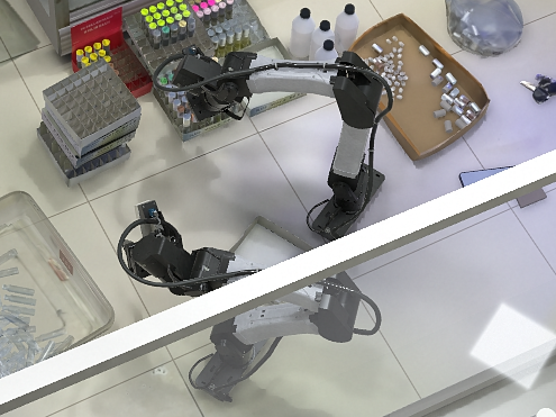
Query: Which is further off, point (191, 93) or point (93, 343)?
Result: Point (191, 93)
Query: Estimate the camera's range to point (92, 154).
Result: 3.1 meters
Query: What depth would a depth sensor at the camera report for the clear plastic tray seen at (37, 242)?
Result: 3.1 meters
